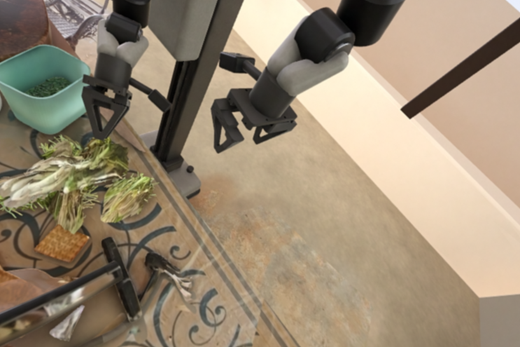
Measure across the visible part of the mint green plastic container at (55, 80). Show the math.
Physical size ≈ 17.3 cm
Edges: (11, 108), (84, 63)
Size in the image = √((84 − 11)² + (108 − 63)²) = 86 px
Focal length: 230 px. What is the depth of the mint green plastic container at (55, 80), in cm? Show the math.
Distance = focal length × physical size ÷ size in the image = 230 × 17.3 ÷ 86 = 46.3 cm
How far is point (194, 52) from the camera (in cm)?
69.3
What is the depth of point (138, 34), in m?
0.426
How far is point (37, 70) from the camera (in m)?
0.506
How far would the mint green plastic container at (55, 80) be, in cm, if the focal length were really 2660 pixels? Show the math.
Distance = focal length × physical size ÷ size in the image = 2660 × 17.3 ÷ 86 = 535.1 cm
